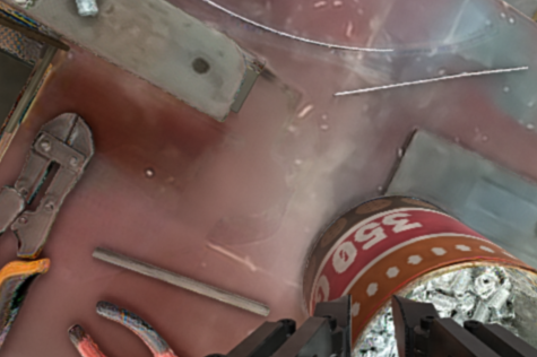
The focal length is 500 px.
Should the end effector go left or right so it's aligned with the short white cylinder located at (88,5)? Relative to the end effector, the short white cylinder located at (88,5) falls on the left.
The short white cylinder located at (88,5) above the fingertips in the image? Yes.
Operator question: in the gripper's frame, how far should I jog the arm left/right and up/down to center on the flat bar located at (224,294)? The sideways and vertical offset from the gripper's axis to the flat bar located at (224,294) is 0.109 metres left and 0.045 metres down.
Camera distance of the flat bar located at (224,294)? Looking through the camera, the flat bar is about 0.391 metres away.
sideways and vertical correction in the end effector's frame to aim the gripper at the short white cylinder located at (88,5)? To center the short white cylinder located at (88,5) on the tool axis, the gripper moves 0.146 metres left and 0.143 metres up.
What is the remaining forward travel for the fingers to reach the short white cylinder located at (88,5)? The approach depth from the fingertips to the short white cylinder located at (88,5) is about 0.029 metres.
